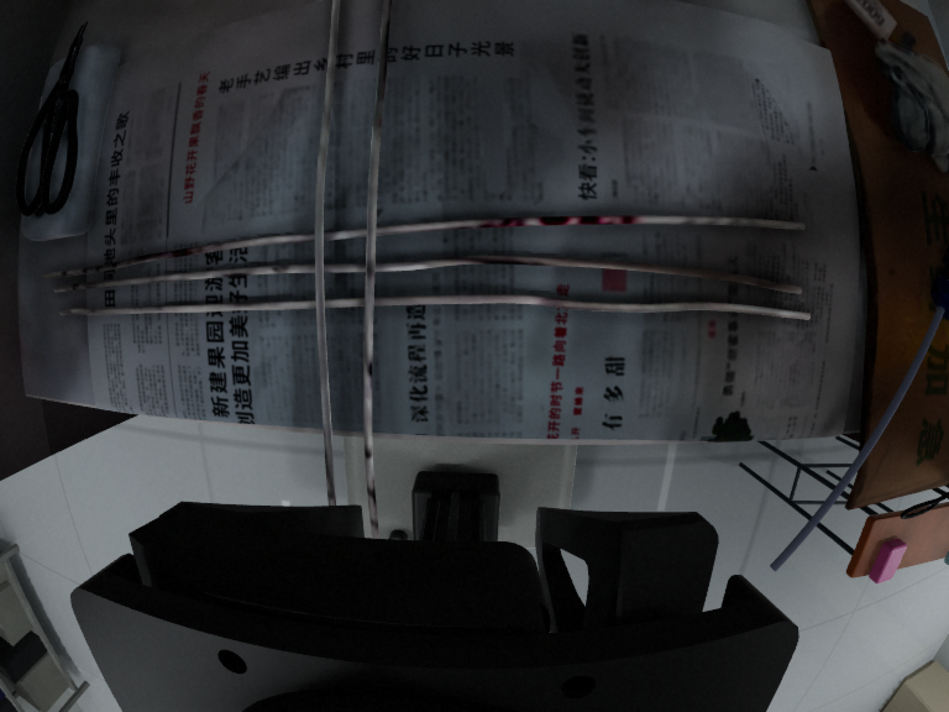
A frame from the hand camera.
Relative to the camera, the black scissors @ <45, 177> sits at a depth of 7.4 inches.
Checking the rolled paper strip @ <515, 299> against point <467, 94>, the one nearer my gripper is the rolled paper strip @ <515, 299>.
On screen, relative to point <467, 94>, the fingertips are lower.
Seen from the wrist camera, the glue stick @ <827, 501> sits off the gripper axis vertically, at 2.0 inches down.
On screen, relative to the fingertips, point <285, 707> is lower.
